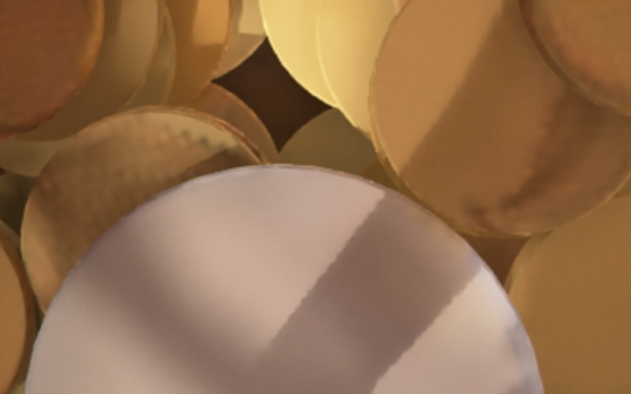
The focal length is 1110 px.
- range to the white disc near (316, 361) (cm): 10.9
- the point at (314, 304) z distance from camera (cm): 10.8
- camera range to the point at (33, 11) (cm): 11.1
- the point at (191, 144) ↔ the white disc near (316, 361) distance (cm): 2.5
